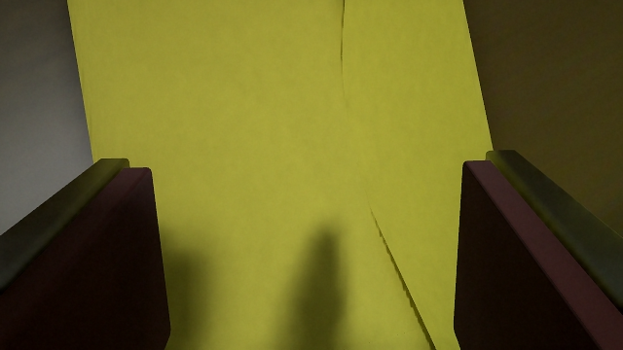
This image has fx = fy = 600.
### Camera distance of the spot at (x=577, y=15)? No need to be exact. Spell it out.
Eight inches.

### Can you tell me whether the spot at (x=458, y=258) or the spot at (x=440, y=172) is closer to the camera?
The spot at (x=458, y=258).

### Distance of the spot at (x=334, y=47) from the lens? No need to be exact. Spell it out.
Six inches.

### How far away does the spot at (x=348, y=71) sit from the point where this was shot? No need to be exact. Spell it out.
Six inches.

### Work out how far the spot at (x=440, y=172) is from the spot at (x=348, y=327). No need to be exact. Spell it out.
Two inches.

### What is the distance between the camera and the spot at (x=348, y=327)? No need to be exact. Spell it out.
Six inches.

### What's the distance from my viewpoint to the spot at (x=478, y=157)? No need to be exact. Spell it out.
Seven inches.

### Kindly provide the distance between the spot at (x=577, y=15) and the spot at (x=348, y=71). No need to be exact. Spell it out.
Three inches.

